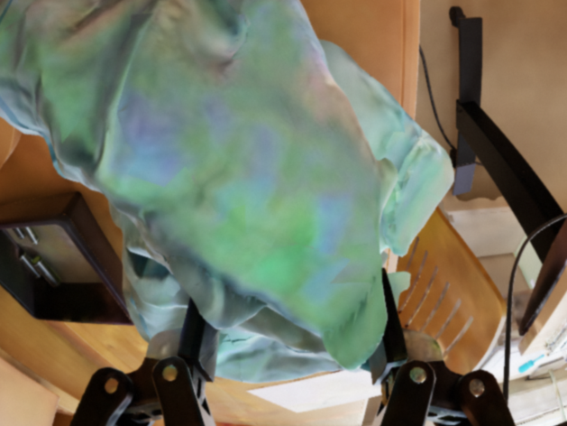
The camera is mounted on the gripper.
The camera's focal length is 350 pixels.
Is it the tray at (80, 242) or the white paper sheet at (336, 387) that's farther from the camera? the white paper sheet
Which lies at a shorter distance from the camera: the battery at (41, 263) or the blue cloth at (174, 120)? the blue cloth
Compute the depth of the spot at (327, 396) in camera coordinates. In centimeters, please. roughly 68.3 cm
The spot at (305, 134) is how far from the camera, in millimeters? roughly 116 mm
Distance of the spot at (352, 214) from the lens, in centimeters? roughly 11.4 cm
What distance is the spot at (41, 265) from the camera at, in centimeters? roughly 35.2 cm
